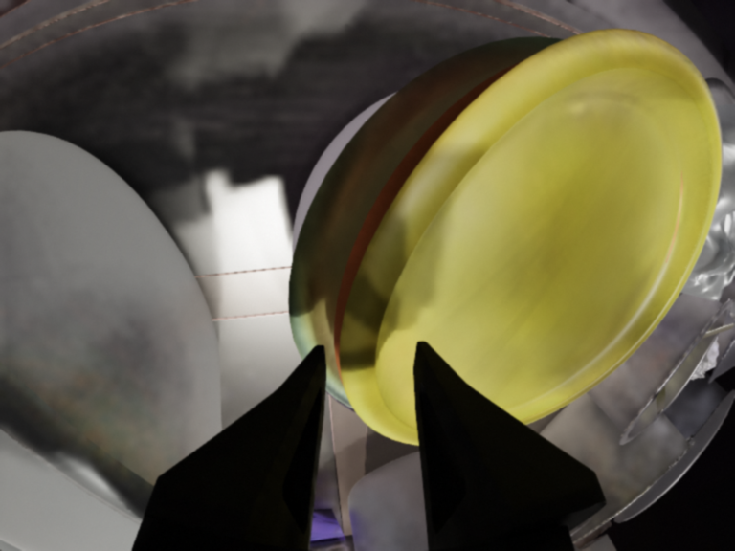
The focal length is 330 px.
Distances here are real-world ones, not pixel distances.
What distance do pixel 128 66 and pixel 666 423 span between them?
841 mm

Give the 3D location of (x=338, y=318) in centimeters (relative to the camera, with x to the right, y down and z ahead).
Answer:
(-1.0, 1.5, 11.6)

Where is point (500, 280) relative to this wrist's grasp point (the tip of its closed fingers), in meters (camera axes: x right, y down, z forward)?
(0.054, -0.027, 0.016)

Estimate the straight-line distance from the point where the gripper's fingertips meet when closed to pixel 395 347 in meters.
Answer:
0.025

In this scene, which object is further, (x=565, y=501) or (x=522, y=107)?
(x=522, y=107)

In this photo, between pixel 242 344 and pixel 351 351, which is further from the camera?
pixel 242 344

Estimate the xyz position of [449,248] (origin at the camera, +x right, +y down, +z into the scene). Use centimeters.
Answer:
(2.9, -1.0, 11.4)

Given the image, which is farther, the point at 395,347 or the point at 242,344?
the point at 242,344

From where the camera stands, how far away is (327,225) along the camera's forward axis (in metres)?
0.116

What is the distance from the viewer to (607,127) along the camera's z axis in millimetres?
100

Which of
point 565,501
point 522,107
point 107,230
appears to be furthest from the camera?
point 107,230

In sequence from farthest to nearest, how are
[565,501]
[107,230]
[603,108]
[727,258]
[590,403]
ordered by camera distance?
[590,403], [727,258], [107,230], [603,108], [565,501]

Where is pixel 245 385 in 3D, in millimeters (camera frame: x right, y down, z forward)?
(-114, 102, 283)

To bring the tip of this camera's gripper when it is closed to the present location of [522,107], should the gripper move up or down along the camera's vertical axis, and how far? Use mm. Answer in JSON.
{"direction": "up", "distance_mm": 72}

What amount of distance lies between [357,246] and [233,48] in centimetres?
15.8

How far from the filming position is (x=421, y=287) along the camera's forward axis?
4.79 inches

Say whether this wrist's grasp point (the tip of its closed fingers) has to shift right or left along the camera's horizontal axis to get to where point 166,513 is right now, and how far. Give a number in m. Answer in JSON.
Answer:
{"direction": "left", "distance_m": 0.032}

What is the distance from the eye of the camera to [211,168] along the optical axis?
0.188m

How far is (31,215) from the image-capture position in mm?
77

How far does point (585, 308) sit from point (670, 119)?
117mm

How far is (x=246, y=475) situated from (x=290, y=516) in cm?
2.5

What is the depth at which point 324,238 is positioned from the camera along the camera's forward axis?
11.9 centimetres

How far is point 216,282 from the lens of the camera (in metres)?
0.227

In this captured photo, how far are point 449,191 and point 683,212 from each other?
0.640 feet

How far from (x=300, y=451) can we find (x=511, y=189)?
0.112m

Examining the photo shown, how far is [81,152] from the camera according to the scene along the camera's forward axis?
138 mm

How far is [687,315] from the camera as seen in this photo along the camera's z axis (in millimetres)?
265
